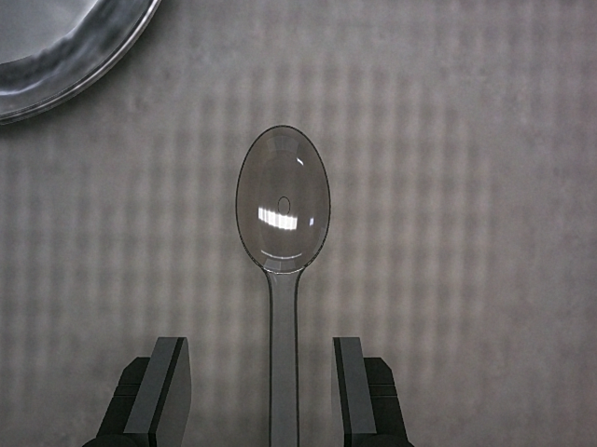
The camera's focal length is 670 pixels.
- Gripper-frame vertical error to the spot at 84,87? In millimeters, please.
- Go 59 mm up.
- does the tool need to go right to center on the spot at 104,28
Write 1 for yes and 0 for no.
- 0
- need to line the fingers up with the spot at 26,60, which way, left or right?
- I'd say left.
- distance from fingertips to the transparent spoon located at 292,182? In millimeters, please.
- Estimated at 71 mm.
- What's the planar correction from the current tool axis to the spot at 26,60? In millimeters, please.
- It's 79 mm left and 63 mm up in the gripper's frame.
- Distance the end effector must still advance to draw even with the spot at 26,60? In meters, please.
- About 0.083 m along the axis.
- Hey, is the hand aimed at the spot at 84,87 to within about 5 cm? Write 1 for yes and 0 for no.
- 0
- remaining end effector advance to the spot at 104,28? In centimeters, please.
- About 8.6 cm, forward only.
